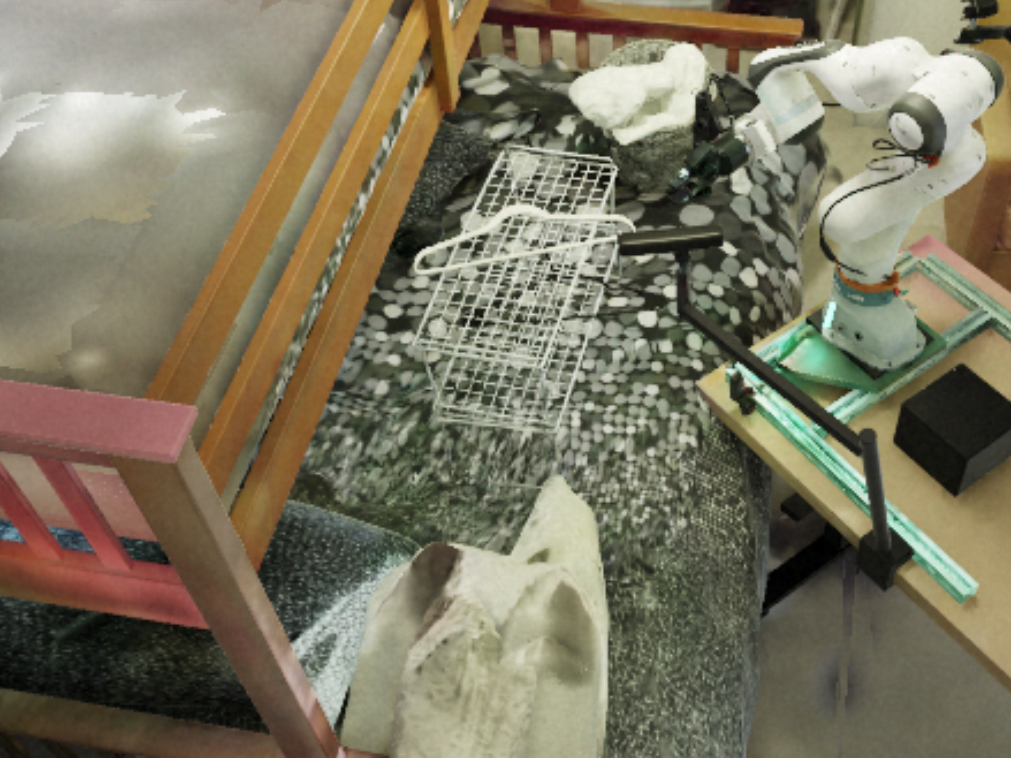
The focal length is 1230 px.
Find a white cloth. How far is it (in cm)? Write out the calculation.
Position in the image: (643, 97)
Edge pixels: (585, 116), (704, 76)
Span in the image = √((704 − 585)² + (116 − 76)²) = 126 px
Real span ≈ 28.1 cm
Distance from the camera = focal length × real span ÷ span in the image = 1230 × 28.1 ÷ 126 = 274.3 cm
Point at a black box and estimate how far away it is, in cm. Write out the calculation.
Position in the image: (943, 429)
Edge pixels: (921, 469), (994, 387)
Span in the image = √((994 − 921)² + (469 − 387)²) = 110 px
Real span ≈ 21.1 cm
Distance from the camera = focal length × real span ÷ span in the image = 1230 × 21.1 ÷ 110 = 235.9 cm
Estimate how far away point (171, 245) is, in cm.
154.6
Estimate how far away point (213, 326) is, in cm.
135.2
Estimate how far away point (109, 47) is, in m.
1.839
